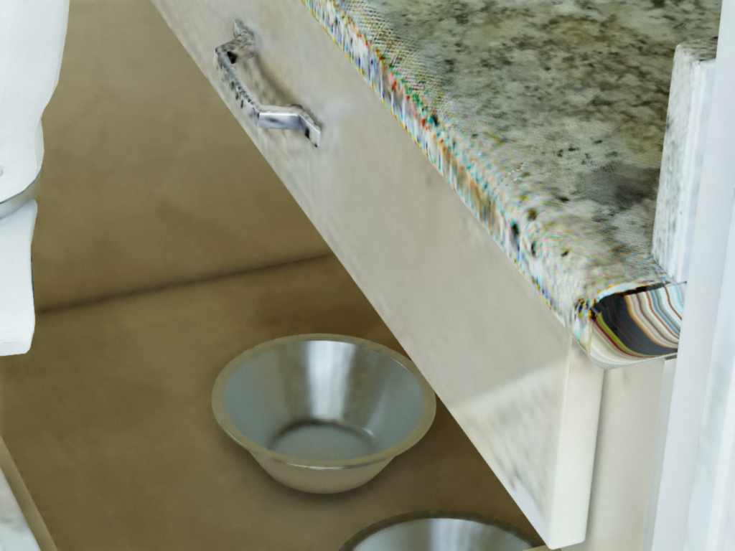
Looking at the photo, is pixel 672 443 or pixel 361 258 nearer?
pixel 672 443

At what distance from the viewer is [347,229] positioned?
1398 millimetres

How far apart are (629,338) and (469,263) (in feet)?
0.516

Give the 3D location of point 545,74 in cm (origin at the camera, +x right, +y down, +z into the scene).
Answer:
(8.2, -9.3, 124.7)

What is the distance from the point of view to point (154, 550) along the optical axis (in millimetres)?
1641

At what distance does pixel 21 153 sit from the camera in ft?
3.621

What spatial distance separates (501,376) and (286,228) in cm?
66.2

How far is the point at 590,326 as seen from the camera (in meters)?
1.104

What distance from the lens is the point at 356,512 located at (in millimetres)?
1680

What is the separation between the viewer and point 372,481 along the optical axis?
1.706 metres

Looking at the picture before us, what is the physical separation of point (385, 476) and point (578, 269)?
0.611m

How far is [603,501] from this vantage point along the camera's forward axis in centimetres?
121.3

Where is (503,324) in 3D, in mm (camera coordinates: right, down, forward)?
(62, 22, 1230)

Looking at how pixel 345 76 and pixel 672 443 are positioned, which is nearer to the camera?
pixel 672 443

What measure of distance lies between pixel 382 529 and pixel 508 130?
446 millimetres

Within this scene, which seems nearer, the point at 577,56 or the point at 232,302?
the point at 577,56

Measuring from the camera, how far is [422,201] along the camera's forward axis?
1294 mm

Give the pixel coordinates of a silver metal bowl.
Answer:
(294, 407)
